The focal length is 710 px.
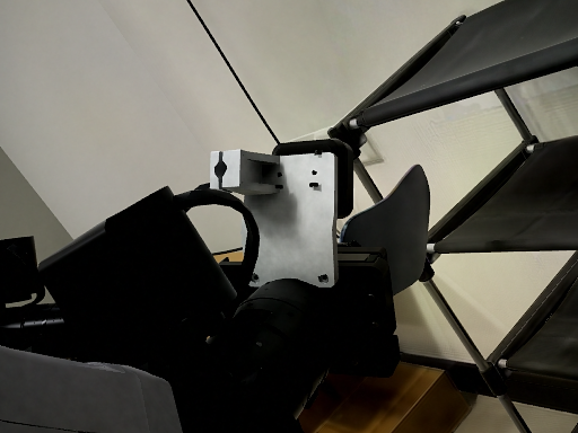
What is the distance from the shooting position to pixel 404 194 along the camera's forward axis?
1.932 feet

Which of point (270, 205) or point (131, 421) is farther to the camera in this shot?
point (270, 205)

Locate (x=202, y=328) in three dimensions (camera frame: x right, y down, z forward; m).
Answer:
(-0.037, 0.048, 0.301)

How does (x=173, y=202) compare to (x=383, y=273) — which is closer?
(x=173, y=202)

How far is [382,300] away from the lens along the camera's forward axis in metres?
0.37

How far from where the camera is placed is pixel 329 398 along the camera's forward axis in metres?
1.55

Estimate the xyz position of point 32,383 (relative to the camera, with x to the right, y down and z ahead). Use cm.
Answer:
(-6.7, 4.4, 18.5)

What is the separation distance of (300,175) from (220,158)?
4.2cm

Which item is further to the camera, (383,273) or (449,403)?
(449,403)

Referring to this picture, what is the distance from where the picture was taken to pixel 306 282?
0.37 meters

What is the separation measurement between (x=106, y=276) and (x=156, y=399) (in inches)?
2.81

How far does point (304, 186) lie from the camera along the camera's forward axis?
36.5 centimetres

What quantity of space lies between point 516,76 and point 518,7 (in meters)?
0.22

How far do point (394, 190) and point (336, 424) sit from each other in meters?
1.05

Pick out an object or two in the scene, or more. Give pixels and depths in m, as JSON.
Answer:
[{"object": "black shoe rack", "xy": [515, 192], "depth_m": 0.855}]

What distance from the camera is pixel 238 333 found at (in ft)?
1.07

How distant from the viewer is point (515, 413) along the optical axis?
901 millimetres

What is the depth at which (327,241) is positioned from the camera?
0.36m
